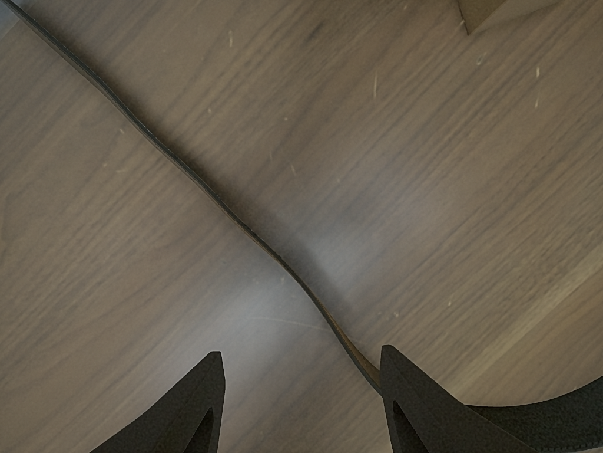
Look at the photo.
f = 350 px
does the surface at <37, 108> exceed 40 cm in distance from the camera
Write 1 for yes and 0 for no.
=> 0
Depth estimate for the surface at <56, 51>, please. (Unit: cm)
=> ~19.4 cm.
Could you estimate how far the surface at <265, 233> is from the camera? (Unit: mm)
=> ~210 mm.
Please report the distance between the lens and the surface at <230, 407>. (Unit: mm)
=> ~217 mm.
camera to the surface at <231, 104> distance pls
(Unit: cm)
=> ~20.3 cm.
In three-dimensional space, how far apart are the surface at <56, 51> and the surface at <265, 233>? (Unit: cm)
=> ~15.6 cm.
